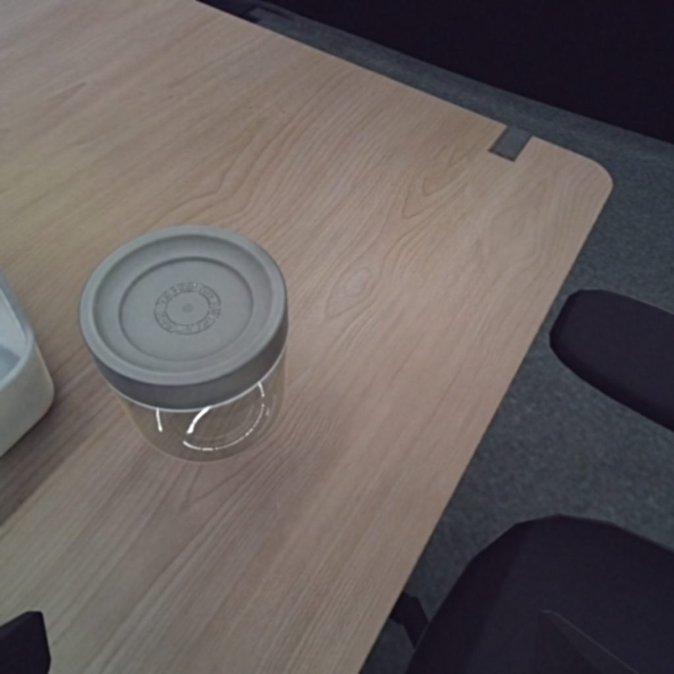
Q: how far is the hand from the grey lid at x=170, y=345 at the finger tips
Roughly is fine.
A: Looks like 0.13 m.
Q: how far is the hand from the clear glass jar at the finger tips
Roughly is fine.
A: Looks like 0.13 m.
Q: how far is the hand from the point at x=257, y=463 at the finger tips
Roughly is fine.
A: Looks like 0.16 m.
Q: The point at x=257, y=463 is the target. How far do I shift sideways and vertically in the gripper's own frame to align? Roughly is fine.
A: Go 0.03 m left and 0.05 m down.
